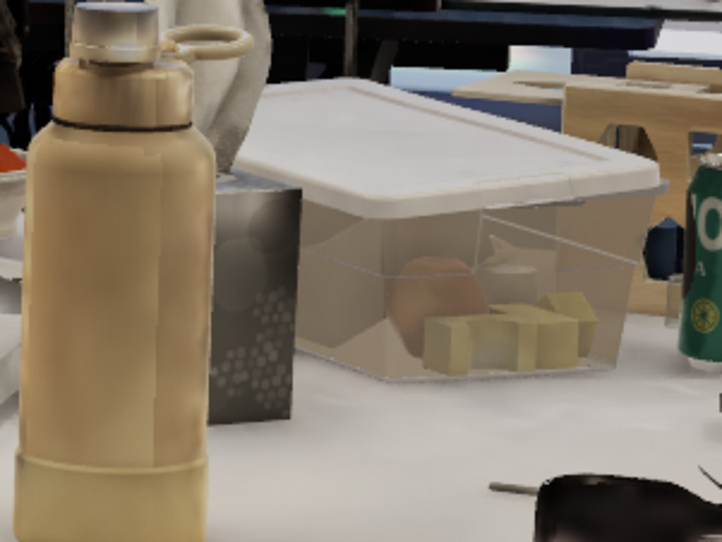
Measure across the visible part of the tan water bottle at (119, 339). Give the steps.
Physical span ≈ 9.0 cm
Endpoints: (21, 335), (210, 343)
Apparent span = √((210 − 21)² + (343 − 335)²) = 189 px
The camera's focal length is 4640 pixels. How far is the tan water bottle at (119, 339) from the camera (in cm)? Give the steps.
Distance from the camera = focal length × physical span ÷ apparent span = 4640 × 9.0 ÷ 189 = 221.0 cm
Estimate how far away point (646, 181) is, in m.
2.65
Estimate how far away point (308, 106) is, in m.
2.86
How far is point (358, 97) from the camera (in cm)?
288.9
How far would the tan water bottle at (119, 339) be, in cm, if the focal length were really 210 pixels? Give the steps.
Distance from the camera = focal length × physical span ÷ apparent span = 210 × 9.0 ÷ 189 = 10.0 cm
